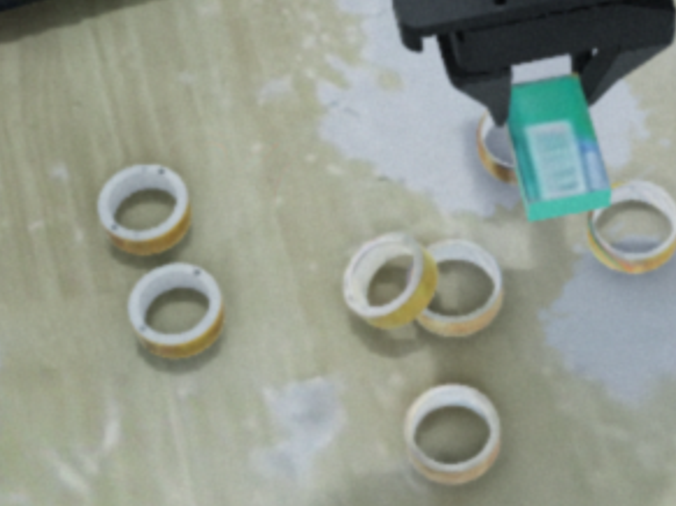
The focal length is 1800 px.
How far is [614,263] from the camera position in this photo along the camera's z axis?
2.261ft

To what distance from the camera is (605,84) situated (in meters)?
0.609

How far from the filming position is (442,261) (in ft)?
2.304

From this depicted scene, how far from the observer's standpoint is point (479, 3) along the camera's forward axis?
1.785ft

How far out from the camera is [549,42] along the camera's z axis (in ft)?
1.842

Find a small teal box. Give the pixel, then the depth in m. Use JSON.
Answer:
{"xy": [570, 179], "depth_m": 0.614}

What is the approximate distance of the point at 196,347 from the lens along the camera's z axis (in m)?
0.688

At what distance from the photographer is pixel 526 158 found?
0.620 m

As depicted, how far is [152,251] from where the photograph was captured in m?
0.715
